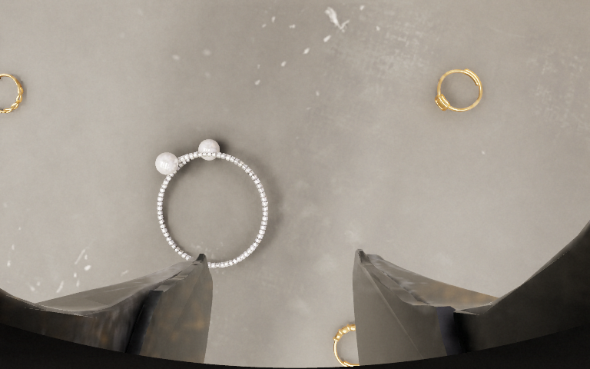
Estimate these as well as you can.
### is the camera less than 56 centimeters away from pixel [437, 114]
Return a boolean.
true

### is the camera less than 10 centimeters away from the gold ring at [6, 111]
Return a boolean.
false

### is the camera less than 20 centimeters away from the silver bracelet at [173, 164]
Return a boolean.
false

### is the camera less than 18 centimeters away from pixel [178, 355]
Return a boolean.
true

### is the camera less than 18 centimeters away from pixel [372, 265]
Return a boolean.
true

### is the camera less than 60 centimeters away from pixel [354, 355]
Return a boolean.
true

